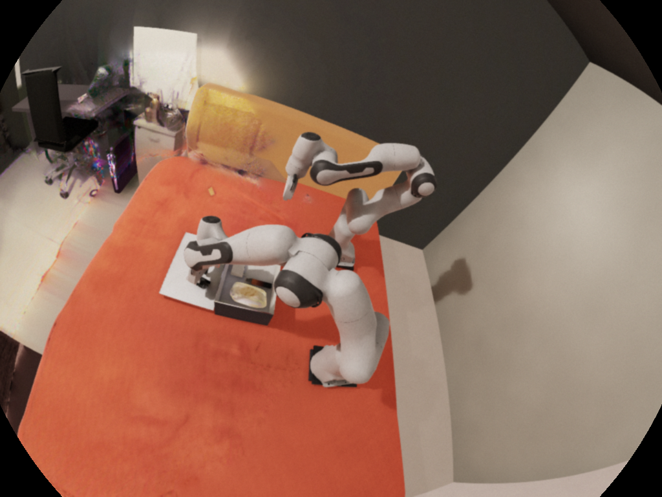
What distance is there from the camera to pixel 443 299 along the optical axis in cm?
211.4

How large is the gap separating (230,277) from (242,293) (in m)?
0.13

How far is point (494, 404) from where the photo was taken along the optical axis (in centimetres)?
124.5

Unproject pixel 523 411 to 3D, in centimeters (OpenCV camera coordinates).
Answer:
(121.3, 102.5, 102.3)

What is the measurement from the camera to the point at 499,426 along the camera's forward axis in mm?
1124

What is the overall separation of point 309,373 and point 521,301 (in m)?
1.45

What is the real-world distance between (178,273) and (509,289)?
6.601 ft

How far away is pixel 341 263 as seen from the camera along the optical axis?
135.1 cm

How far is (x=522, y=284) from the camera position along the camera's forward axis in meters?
1.38

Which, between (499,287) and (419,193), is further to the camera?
(499,287)

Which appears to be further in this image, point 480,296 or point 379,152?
point 480,296

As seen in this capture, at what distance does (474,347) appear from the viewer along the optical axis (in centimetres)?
161.8

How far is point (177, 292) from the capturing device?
2.943ft

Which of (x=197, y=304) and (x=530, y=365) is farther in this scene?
(x=530, y=365)

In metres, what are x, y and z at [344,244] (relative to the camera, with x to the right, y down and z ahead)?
(0.066, -0.018, 1.256)

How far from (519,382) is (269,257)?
1.70 meters

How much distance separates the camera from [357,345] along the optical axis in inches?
25.49
